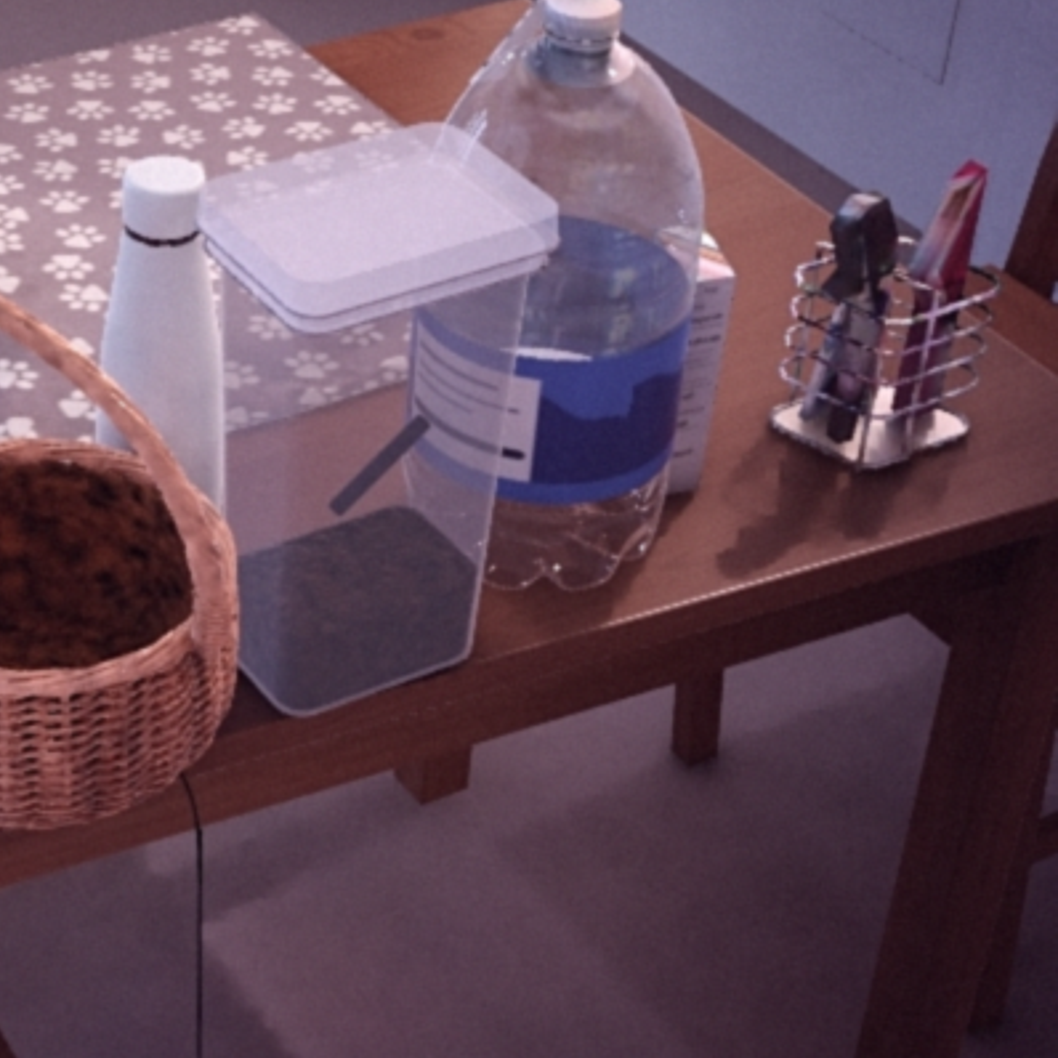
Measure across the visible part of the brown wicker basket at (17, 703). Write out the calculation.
Real size ≈ 25.3 cm
Edges: (34, 316), (34, 829)
Size in the image = 829 - 316 = 513 px
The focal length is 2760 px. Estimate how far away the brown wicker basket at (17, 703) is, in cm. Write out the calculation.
Depth = focal length · real size / size in the image = 2760 · 25.3 / 513 = 136.1 cm
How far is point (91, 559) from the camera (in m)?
1.48
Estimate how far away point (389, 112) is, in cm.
199.3
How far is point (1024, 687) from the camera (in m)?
1.76
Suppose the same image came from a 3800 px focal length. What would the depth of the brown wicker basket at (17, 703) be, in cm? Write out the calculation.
Depth = focal length · real size / size in the image = 3800 · 25.3 / 513 = 187.4 cm
